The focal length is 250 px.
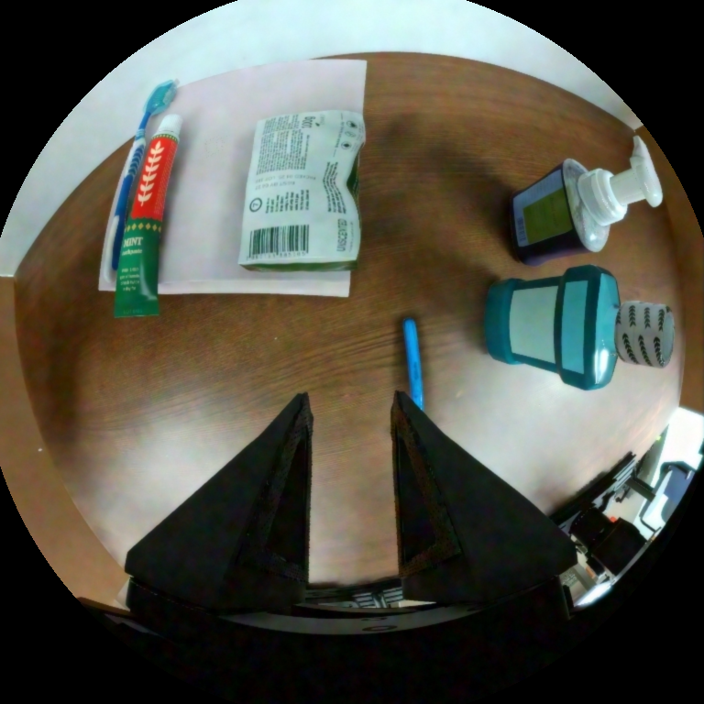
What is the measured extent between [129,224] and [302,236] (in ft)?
0.381

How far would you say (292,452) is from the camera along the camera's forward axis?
63 mm

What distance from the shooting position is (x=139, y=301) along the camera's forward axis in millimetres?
114

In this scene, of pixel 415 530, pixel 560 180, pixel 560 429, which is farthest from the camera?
pixel 560 429

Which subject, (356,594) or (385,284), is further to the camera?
(356,594)

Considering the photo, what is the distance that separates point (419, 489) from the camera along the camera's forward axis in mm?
76

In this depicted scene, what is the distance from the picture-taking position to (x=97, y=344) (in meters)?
0.215

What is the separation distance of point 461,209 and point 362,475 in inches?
11.29

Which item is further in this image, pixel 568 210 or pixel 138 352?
pixel 138 352

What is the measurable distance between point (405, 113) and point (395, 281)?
0.204 metres

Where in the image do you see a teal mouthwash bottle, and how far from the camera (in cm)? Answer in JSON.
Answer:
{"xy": [527, 312], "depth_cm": 15.8}

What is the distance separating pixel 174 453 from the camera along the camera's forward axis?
23.7 centimetres

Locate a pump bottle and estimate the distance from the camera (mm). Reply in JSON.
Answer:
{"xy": [565, 232], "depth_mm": 135}

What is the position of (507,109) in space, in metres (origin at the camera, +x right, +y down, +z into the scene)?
(0.209, -0.327, 0.183)

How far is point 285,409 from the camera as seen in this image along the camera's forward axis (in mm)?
76

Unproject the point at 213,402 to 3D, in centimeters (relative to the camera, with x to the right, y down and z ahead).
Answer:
(-14.1, 5.2, 22.9)

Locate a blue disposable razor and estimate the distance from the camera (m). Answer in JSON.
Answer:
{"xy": [416, 368], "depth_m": 0.211}

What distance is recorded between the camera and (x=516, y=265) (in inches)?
8.50

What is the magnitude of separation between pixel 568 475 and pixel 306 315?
0.437 meters

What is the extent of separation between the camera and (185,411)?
0.229m
